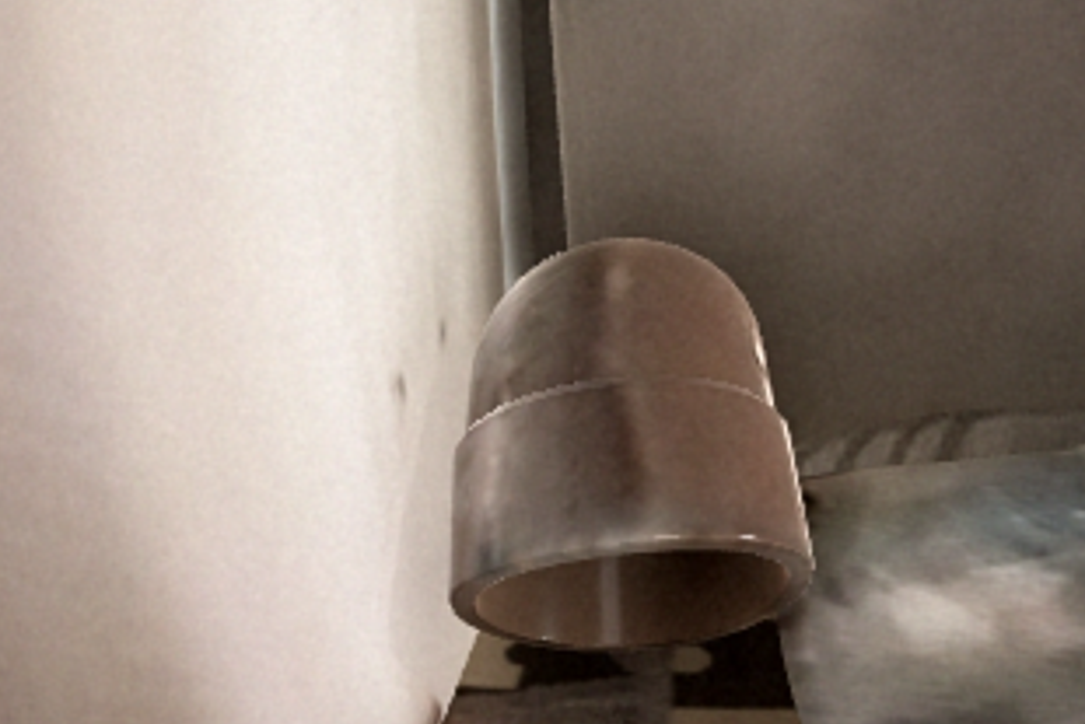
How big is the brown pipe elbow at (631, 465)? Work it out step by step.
Real size ≈ 4.7 cm
Edges: (631, 238), (631, 650)
Size in pixels = 650 - 238 = 412 px
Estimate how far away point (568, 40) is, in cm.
12.6
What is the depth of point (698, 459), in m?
0.067
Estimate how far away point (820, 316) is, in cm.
13.2
